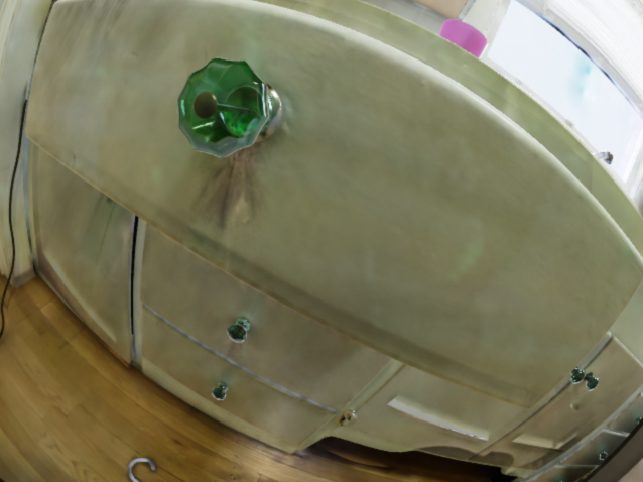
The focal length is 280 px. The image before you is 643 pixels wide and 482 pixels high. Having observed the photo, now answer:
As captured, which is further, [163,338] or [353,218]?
[163,338]

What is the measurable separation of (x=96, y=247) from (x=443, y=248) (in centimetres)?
63.1

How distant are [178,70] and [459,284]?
0.510 ft

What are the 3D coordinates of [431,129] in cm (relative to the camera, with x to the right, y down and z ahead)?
(4.0, -4.0, 9.1)

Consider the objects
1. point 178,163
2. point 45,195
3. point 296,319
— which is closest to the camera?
point 178,163

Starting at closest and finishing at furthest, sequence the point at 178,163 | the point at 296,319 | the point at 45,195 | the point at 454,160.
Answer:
1. the point at 454,160
2. the point at 178,163
3. the point at 296,319
4. the point at 45,195

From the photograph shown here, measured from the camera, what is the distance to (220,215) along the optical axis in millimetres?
120

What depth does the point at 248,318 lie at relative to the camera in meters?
0.424

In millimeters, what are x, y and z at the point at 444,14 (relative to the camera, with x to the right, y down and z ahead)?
(377, -690, 608)

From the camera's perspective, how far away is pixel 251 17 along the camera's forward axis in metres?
0.087

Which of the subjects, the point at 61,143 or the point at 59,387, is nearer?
the point at 61,143

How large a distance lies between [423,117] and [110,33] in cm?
17.0

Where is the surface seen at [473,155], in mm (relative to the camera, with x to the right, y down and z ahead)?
(56, -32, 91)

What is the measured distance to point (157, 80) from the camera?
102mm

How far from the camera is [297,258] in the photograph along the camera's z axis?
0.120m

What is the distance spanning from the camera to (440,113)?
88 millimetres

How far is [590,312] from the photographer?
99 mm

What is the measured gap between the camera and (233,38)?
0.091 meters

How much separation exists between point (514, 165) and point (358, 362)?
39.4 cm

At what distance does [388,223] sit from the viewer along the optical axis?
107 mm

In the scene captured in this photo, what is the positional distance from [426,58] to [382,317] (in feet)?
0.906

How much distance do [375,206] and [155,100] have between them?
0.112 meters

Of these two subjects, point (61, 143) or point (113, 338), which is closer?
point (61, 143)
